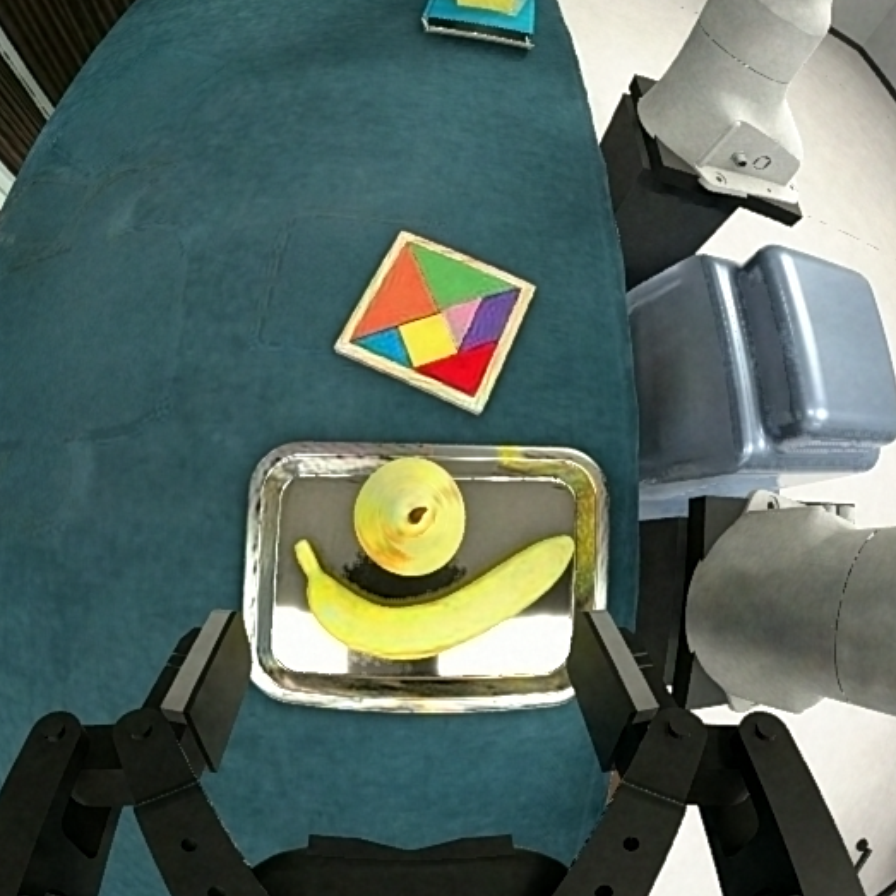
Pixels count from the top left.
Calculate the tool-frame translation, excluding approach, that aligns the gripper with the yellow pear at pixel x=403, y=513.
Left by 0.3cm; down by 2.1cm.

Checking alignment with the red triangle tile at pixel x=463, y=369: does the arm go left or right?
Right.

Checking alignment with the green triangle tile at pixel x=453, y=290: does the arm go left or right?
Right.

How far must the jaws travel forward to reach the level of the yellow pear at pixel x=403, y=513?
11.2cm.

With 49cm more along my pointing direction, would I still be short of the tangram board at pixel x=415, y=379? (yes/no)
No.

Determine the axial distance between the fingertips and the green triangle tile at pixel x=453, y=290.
28.2cm.

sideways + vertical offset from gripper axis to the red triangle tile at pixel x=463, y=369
Right by 4.0cm; up by 2.7cm.

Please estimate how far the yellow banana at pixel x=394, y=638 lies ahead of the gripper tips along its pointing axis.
13.5cm.

